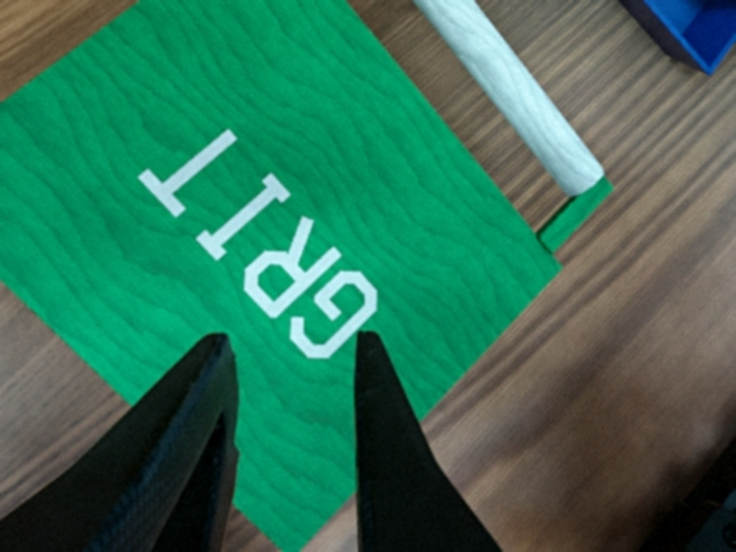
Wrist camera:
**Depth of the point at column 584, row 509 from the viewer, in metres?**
0.298 meters.

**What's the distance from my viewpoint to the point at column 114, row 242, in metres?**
0.171 meters.

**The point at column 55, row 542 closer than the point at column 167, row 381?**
Yes.

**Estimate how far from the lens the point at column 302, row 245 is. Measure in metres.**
0.186 meters.

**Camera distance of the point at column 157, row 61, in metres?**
0.176 meters.

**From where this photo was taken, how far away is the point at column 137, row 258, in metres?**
0.173 meters.

